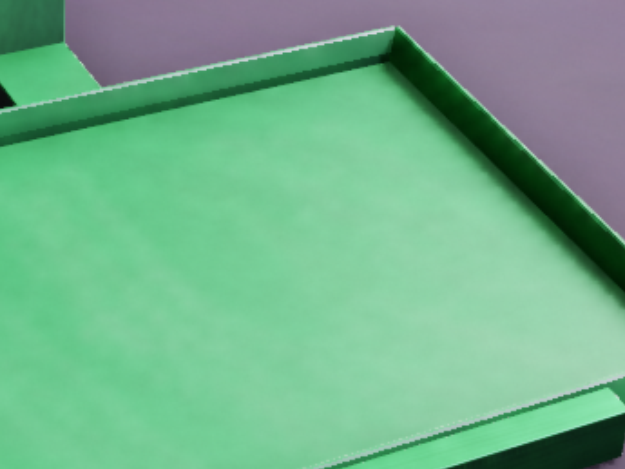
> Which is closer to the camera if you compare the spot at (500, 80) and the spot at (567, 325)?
Comparing how far the spot at (500, 80) and the spot at (567, 325) are from the camera, the nearer is the spot at (567, 325).
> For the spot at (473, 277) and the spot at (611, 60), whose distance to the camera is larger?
For the spot at (473, 277) versus the spot at (611, 60), the deeper object is the spot at (611, 60).
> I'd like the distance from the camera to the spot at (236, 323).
From the look of it, the spot at (236, 323) is 347 millimeters from the camera.
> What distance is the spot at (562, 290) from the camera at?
Looking through the camera, the spot at (562, 290) is about 360 millimeters away.
